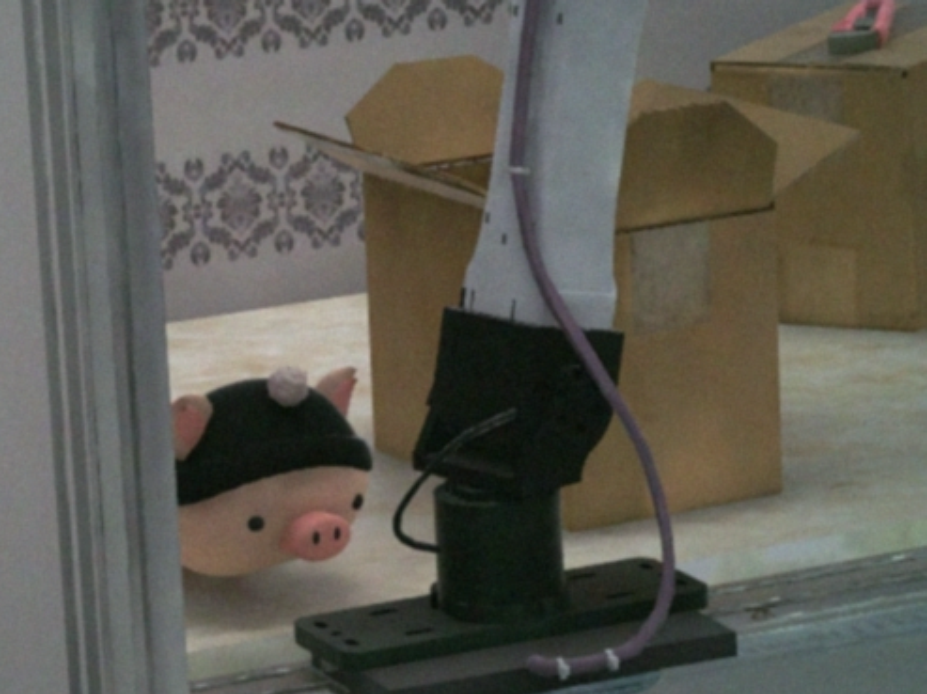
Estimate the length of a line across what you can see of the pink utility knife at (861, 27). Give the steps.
Actual span ≈ 3.5 cm
Edges: (832, 27), (888, 27)
Span in pixels = 888 - 832 = 56 px
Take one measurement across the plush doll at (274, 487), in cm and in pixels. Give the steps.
Actual span ≈ 9.5 cm
Edges: (267, 378), (279, 564)
Span in pixels = sqrt((279 - 267)^2 + (564 - 378)^2) = 186 px
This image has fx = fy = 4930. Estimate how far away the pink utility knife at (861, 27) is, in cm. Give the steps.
Depth = focal length * actual span / span in pixels = 4930 * 3.5 / 56 = 308.1 cm
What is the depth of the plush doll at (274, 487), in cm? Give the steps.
Depth = focal length * actual span / span in pixels = 4930 * 9.5 / 186 = 251.8 cm
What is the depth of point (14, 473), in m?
2.087
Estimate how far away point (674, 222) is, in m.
2.750
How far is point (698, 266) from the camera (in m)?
2.638
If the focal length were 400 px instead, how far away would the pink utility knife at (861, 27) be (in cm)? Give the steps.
Depth = focal length * actual span / span in pixels = 400 * 3.5 / 56 = 25.0 cm
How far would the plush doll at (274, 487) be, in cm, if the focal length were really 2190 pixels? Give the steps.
Depth = focal length * actual span / span in pixels = 2190 * 9.5 / 186 = 111.9 cm
